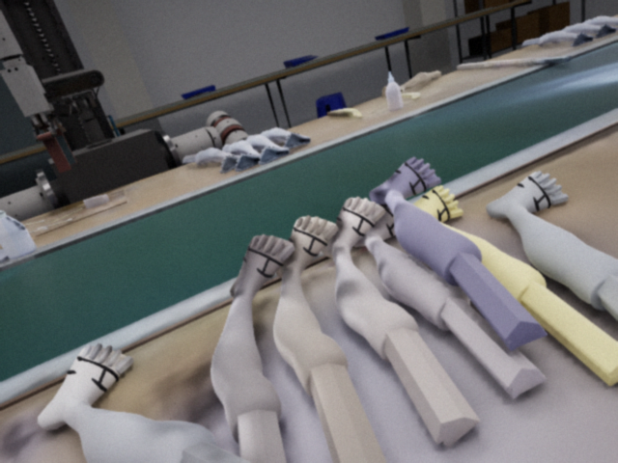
* **farther object (the surface at (495, 327) | the white leg model at (205, 158)):** The white leg model at (205, 158).
* **farther object (the surface at (388, 183) | the surface at (350, 292)):** The surface at (388, 183).
* **farther object (the surface at (17, 299) | the surface at (529, 339)):** The surface at (17, 299).
* **farther object (the surface at (235, 284) | the surface at (221, 379)):** The surface at (235, 284).
* **estimated 3D distance, the white leg model at (205, 158) to the surface at (529, 339):** 845 mm.
* **the surface at (495, 327) distance from the surface at (235, 284):** 214 mm.
